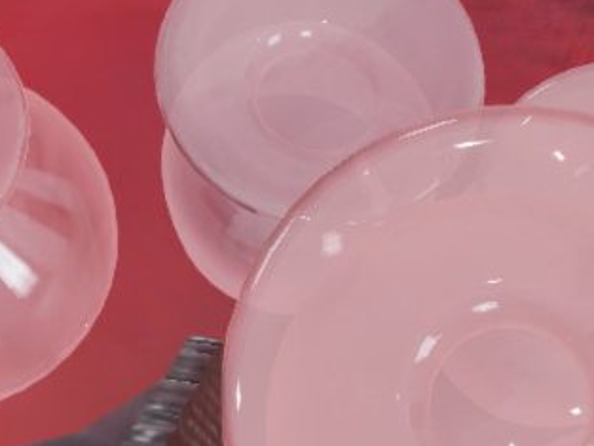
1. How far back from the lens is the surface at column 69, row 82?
34.5cm.
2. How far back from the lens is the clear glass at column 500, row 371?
13.1cm.
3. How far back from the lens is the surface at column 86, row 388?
31.9cm.
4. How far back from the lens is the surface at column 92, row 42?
34.9cm.
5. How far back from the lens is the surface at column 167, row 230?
33.4cm.
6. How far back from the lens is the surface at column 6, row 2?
34.9cm.
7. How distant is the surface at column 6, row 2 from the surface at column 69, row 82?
I'd say 2.7cm.
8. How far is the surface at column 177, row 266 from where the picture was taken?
33.1cm, roughly.
